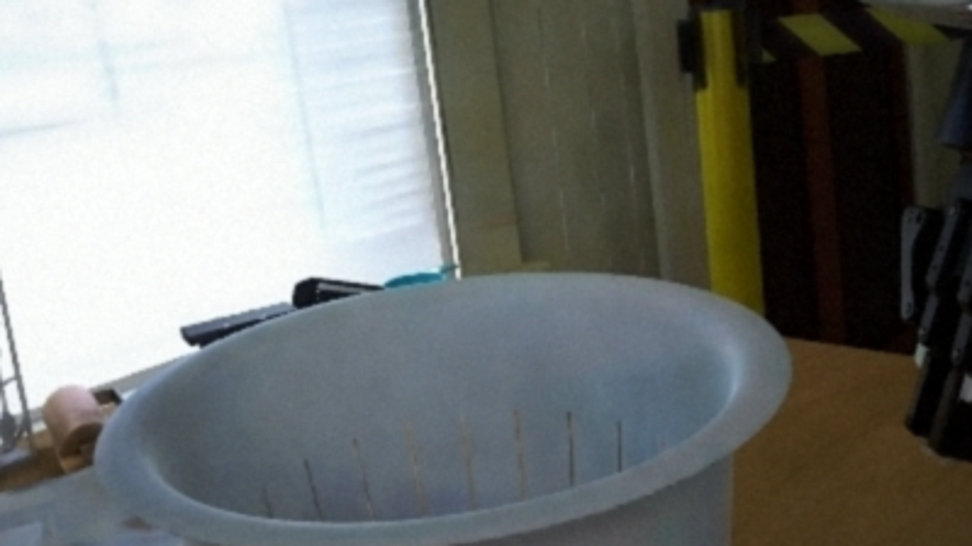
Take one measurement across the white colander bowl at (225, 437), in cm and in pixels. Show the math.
True size ≈ 21.5 cm
Edges: (95, 460), (732, 460)
Apparent size = 732 - 95 = 637 px
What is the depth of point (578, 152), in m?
1.384
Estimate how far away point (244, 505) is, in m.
0.436
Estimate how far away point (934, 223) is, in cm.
45.6
